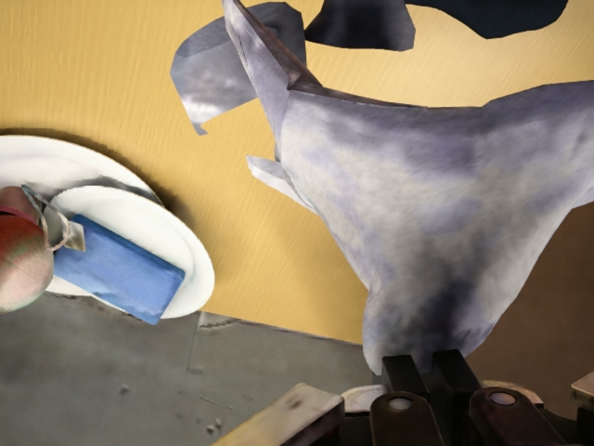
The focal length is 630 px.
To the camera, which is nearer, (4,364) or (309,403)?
(309,403)

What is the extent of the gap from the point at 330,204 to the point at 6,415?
54.1cm

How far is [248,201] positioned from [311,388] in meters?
0.47

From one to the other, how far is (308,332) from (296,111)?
61.4 centimetres

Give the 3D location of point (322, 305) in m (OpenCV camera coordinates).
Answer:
(0.029, 0.092, 0.705)

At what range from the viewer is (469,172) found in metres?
0.14

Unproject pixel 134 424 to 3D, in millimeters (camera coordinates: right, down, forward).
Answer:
(-160, 197, 617)

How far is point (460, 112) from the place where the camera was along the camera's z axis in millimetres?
135

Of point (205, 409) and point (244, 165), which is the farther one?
point (205, 409)

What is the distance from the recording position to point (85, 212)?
591 millimetres

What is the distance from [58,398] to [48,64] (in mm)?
321

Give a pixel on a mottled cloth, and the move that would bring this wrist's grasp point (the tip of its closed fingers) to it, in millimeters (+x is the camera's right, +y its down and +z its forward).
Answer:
[433, 199], offset (0, -43, -29)

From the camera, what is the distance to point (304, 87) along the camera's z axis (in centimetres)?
15.1

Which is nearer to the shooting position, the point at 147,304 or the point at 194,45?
the point at 194,45

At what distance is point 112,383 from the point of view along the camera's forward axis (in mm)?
636

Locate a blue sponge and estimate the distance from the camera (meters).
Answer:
(128, 273), 0.604 meters

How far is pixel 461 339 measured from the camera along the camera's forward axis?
0.494ft

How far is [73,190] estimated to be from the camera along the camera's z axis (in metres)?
0.55

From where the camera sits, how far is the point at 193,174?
559mm

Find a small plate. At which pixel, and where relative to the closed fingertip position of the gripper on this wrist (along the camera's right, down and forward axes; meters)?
(98, 203), offset (-0.212, -0.055, 0.411)
